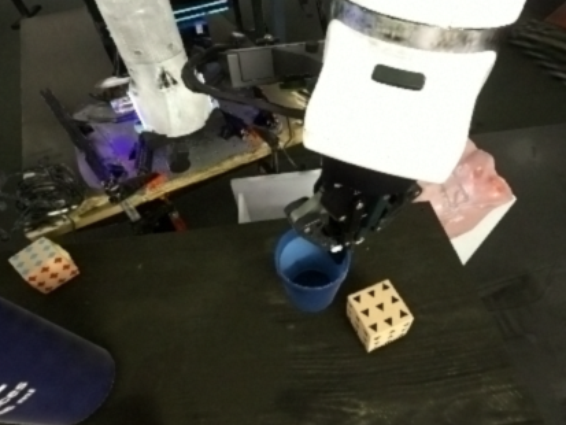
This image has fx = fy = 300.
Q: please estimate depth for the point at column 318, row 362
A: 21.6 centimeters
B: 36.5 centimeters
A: B: 36.5 centimeters
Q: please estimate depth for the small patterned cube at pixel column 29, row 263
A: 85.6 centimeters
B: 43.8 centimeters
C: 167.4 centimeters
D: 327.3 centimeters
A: B: 43.8 centimeters
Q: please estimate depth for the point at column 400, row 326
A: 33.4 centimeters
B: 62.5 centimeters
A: A: 33.4 centimeters
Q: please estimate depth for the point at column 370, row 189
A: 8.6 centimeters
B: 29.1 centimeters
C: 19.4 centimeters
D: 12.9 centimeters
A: C: 19.4 centimeters
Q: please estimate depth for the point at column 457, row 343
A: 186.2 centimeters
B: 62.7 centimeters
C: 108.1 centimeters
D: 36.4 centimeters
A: D: 36.4 centimeters
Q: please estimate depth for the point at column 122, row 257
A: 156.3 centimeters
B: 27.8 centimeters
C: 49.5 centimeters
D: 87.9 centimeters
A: C: 49.5 centimeters
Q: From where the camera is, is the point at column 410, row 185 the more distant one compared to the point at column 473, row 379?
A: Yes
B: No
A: B: No
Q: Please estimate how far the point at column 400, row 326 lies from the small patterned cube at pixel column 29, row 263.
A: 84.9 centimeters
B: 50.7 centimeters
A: B: 50.7 centimeters
